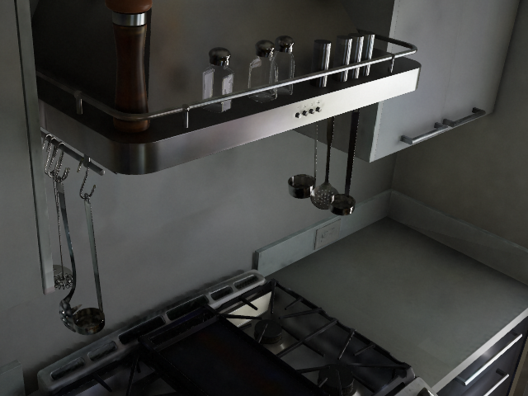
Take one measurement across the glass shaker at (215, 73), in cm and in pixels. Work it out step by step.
Physical size ~ 5.1 cm
Edge pixels: (202, 73), (234, 73)
Apparent size = 234 - 202 = 32 px
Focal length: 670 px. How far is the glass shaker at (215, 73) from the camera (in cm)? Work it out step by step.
Distance = focal length * physical size / apparent size = 670 * 5.1 / 32 = 106.8 cm
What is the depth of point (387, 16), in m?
1.539
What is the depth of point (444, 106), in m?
1.871
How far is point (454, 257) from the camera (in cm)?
228.4
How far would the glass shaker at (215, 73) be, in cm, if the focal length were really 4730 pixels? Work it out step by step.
Distance = focal length * physical size / apparent size = 4730 * 5.1 / 32 = 753.8 cm
